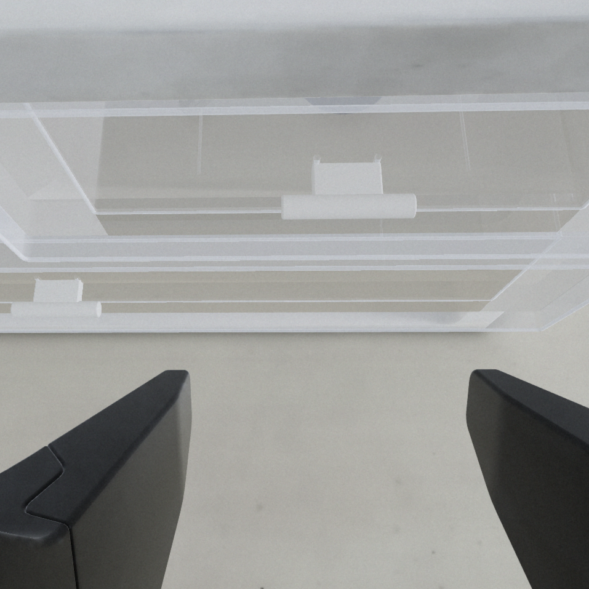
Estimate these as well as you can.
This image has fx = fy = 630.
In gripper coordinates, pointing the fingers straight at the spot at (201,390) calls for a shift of 4.0 cm left and 9.3 cm down.
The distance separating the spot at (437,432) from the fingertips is 20.7 cm.
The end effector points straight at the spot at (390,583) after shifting 4.5 cm right and 15.7 cm down.
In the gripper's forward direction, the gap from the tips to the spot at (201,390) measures 17.6 cm.
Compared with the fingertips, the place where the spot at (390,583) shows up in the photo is lower.
